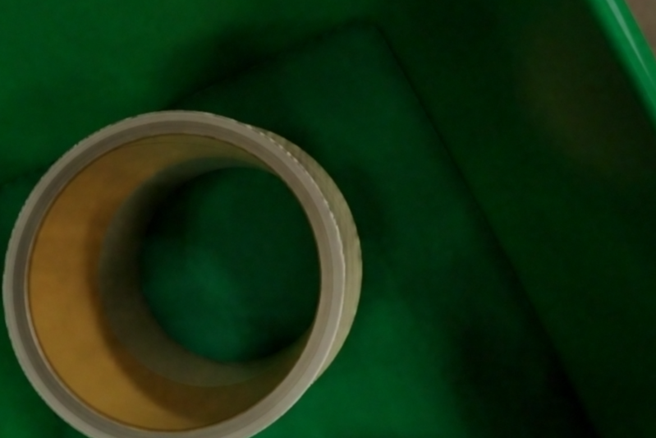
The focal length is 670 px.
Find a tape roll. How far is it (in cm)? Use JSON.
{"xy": [41, 267], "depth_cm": 17.7}
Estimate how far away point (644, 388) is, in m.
0.19
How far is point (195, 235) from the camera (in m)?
0.27
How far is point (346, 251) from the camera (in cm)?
21.9
